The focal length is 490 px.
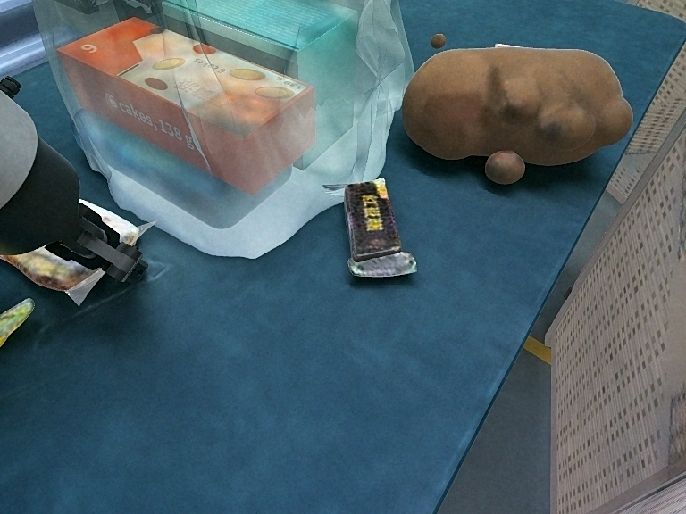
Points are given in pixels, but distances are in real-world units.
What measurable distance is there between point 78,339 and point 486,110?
1.402ft

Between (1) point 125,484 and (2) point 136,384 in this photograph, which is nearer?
(1) point 125,484

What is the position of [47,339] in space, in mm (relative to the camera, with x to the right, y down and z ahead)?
(-240, 67, 394)

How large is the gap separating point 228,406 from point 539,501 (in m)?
0.917

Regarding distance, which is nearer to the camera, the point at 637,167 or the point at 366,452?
the point at 366,452

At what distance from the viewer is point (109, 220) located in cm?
44.8

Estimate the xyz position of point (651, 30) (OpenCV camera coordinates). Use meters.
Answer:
(0.501, -0.367, 0.787)

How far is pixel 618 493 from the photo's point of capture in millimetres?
743

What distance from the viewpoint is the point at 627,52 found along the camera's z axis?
738mm

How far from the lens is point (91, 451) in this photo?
0.338 metres

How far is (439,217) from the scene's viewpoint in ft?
1.628

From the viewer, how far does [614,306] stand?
0.877 metres

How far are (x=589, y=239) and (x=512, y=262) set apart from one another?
1.220 metres

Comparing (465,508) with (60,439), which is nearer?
(60,439)

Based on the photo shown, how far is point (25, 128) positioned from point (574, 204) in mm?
487

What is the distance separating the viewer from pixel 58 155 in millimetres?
304

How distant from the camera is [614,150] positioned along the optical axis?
1.891ft
